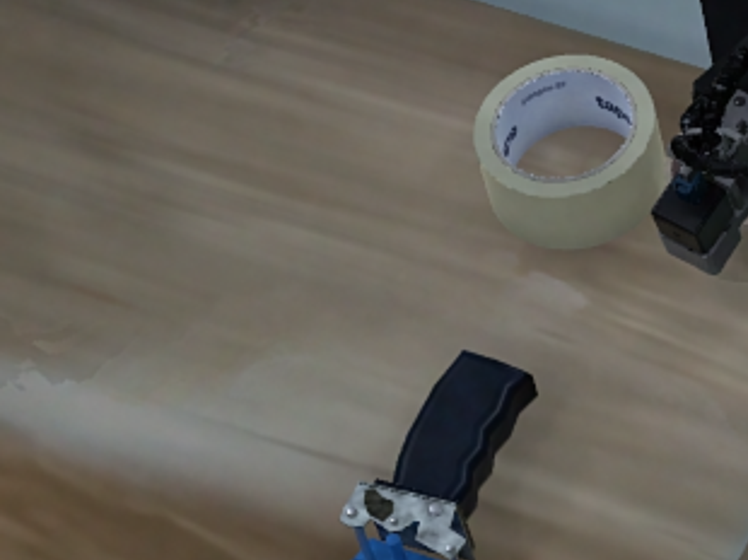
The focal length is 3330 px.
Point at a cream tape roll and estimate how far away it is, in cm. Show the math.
Location: (628, 194)
Endpoints: (544, 58), (598, 245)
Size in pixels = sqrt((598 - 544)^2 + (245 - 58)^2) = 195 px
True size ≈ 11.2 cm
Depth = focal length * true size / size in pixels = 3330 * 11.2 / 195 = 191.3 cm
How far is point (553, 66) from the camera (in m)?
1.853
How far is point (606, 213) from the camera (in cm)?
181.7
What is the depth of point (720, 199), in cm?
163.7
